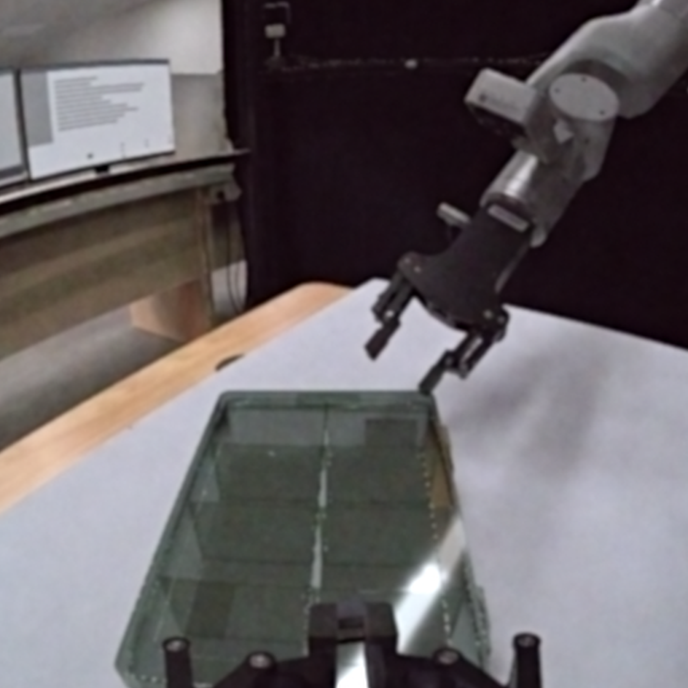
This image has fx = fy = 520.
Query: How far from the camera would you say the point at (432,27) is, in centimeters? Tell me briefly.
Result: Along the camera's viewing axis, the point at (432,27) is 122.4 cm out.
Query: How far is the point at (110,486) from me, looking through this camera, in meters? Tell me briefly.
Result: From the lens, the point at (110,486) is about 0.300 m away.
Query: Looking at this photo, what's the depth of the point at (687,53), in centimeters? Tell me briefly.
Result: The camera sees the point at (687,53) at a depth of 36.2 cm.
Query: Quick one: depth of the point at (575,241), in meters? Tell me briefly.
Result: The point at (575,241) sits 1.251 m from the camera.
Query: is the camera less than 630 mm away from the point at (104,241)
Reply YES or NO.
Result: NO
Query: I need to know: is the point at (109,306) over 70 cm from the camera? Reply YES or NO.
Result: YES
